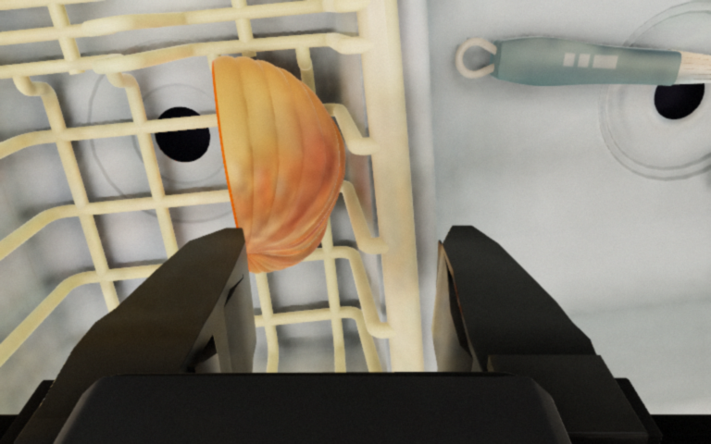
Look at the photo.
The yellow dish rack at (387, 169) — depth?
Seen from the camera, the yellow dish rack at (387, 169) lies at a depth of 12.5 cm.
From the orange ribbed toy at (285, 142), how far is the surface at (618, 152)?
The vector from the orange ribbed toy at (285, 142) to the surface at (618, 152) has a length of 13.6 cm.
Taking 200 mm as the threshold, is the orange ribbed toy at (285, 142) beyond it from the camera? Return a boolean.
false
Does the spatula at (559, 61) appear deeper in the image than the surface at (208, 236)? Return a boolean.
true
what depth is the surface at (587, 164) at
The distance between the lens and the surface at (587, 164) is 20.0 cm.
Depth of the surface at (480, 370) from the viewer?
The distance from the camera to the surface at (480, 370) is 6.6 cm.
